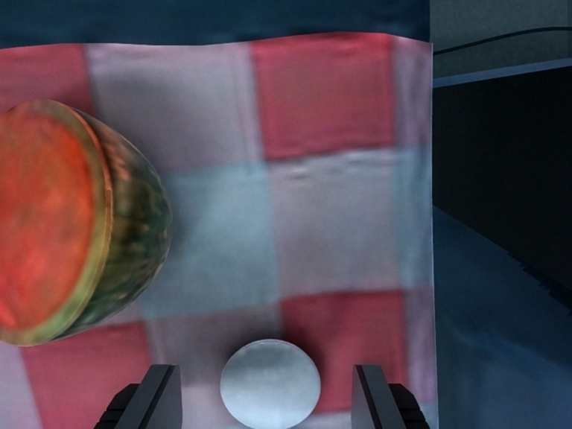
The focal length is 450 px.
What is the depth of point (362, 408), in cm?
10.9
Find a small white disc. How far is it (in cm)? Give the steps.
Position in the image: (258, 369)
Edges: (220, 384), (321, 384)
Size in the image = 321 - 220 = 101 px
True size ≈ 2.9 cm
Distance = focal length * true size / size in the image = 450 * 2.9 / 101 = 12.9 cm
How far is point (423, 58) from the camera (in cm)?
11.8
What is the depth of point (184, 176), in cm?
12.5
